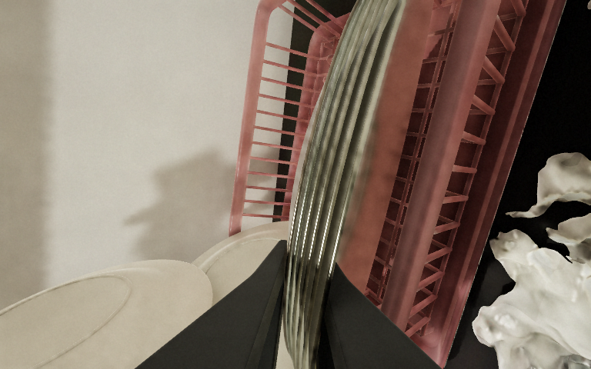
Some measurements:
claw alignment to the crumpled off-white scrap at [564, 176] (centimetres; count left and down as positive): (-16.4, -0.5)
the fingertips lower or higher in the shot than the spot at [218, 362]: higher
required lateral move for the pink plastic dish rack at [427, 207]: right
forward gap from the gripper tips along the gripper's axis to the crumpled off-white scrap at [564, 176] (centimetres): 7.0
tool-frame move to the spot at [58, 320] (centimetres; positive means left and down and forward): (19.1, 11.4, 3.9)
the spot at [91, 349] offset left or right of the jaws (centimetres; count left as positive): 14.0
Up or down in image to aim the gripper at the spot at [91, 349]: down
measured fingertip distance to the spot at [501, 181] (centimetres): 17.0
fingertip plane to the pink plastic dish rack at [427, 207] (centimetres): 3.7
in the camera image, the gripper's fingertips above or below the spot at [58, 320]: above
